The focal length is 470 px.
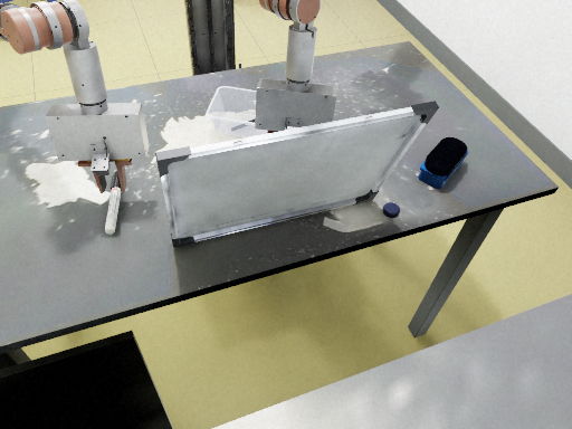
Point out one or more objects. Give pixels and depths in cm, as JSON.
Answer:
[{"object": "white marker", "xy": [114, 200], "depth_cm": 88.1}, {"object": "small whiteboard", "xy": [240, 189], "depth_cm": 73.2}, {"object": "board eraser", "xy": [436, 169], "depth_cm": 94.2}]

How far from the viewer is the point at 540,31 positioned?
2.048 m

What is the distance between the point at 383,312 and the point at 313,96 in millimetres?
1005

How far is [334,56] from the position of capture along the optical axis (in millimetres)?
1283

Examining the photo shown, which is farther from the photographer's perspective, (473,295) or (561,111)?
(561,111)

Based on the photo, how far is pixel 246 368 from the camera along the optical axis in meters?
1.474

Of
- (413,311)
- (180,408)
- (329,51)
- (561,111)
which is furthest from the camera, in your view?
(329,51)

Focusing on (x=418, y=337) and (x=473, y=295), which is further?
(x=473, y=295)

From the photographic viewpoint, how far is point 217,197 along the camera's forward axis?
0.732 meters

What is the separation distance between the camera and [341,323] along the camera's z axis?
159.2 centimetres

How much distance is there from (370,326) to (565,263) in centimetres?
84.8

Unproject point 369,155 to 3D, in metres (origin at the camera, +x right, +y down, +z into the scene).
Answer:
(0.136, -0.096, 0.768)

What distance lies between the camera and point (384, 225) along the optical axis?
90.4 cm

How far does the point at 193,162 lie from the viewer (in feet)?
2.022

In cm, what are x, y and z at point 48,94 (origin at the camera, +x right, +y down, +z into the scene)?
(-116.5, -59.0, 230.4)

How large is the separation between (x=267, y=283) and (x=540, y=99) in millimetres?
1512

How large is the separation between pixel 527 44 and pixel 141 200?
1.978m

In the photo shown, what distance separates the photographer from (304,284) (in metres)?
1.684
